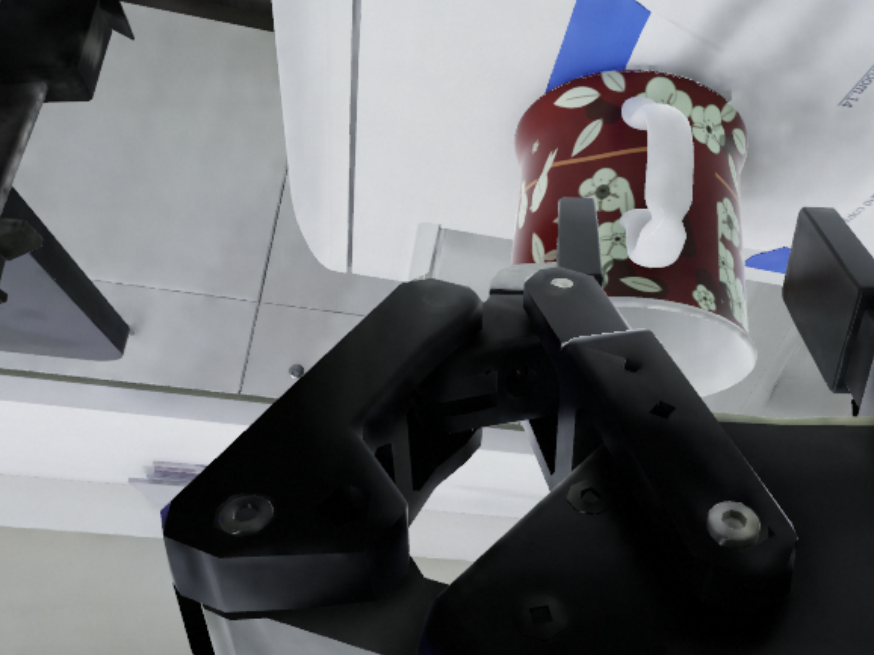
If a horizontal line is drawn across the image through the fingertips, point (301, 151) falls above it.
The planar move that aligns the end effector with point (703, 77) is 1.0 inches to the right and 0.1 inches up.
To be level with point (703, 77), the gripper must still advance 5.2 inches.
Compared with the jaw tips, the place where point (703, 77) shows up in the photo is higher.
